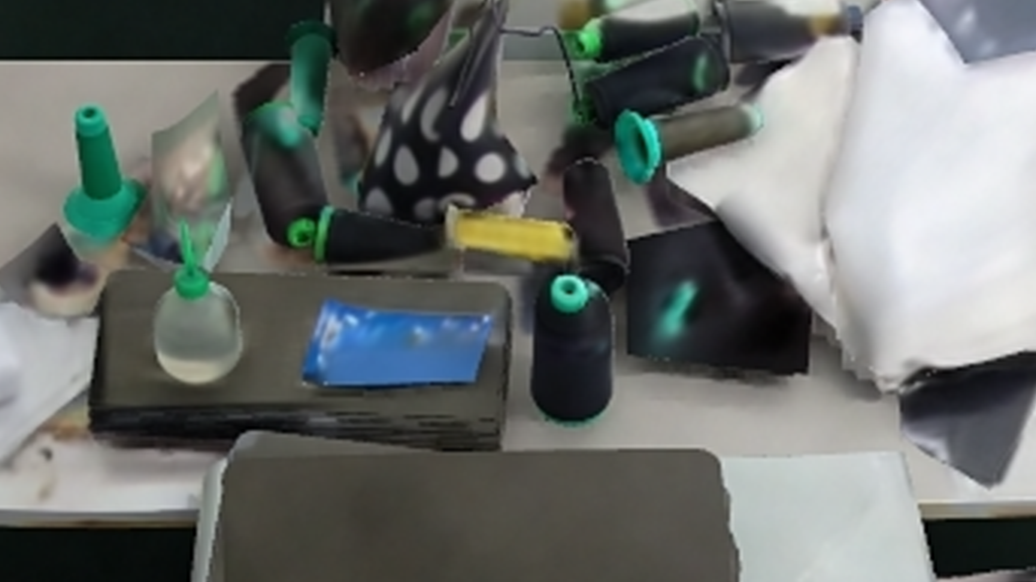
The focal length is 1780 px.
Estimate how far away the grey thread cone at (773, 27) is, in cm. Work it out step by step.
Real span ≈ 13.7 cm
Endpoints: (721, 33), (863, 19)
Apparent span = √((863 - 721)² + (33 - 19)²) = 143 px
Distance from the camera = focal length × real span / apparent span = 1780 × 13.7 / 143 = 170.5 cm
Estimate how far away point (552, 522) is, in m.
1.144
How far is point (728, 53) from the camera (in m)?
1.671
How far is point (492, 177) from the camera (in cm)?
149.2
